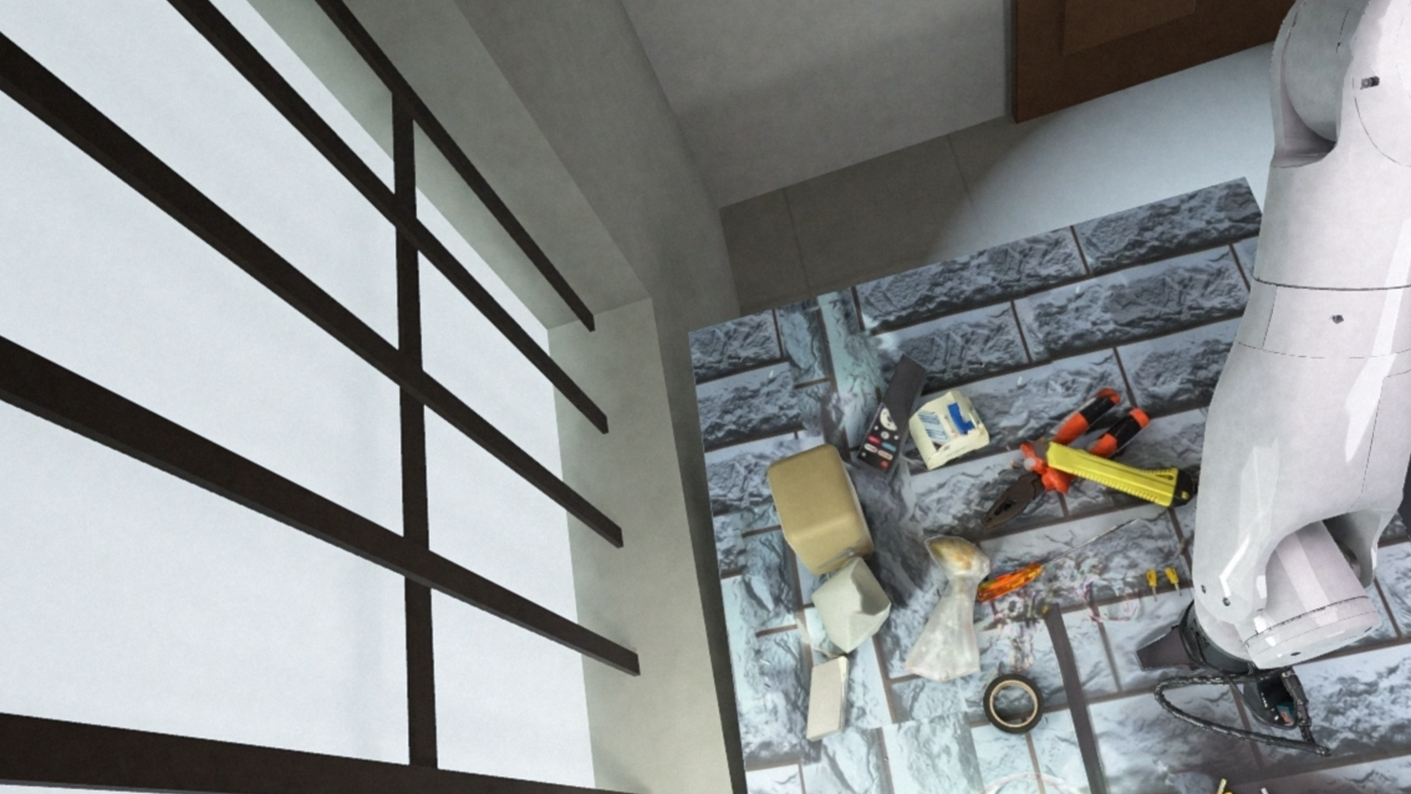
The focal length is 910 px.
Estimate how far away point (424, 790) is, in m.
0.60
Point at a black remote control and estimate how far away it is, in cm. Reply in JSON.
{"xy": [892, 418], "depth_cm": 100.0}
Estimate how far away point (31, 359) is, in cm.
40.4
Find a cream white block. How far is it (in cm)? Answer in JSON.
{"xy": [936, 437], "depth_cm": 93.5}
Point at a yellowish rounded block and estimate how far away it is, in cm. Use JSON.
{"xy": [799, 490], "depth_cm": 88.2}
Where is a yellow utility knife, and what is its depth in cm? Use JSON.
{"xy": [1161, 492], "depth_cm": 91.4}
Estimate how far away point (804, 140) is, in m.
2.05
